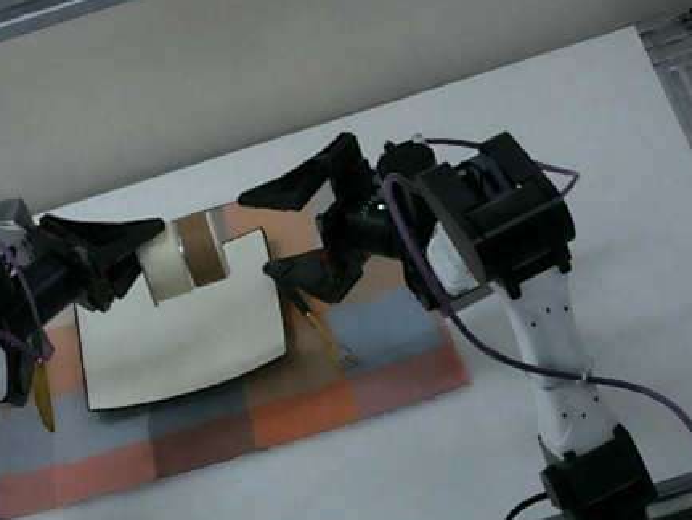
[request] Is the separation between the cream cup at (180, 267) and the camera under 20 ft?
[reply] Yep.
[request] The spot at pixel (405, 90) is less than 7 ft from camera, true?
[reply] Nope.
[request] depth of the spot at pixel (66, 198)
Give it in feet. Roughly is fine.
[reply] 13 ft or so.
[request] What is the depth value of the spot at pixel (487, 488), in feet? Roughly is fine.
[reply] Roughly 11 ft.
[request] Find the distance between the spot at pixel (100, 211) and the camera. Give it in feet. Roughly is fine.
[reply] Somewhere near 13 ft.
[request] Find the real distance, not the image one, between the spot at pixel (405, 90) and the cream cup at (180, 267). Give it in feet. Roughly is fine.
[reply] Just about 2 ft.
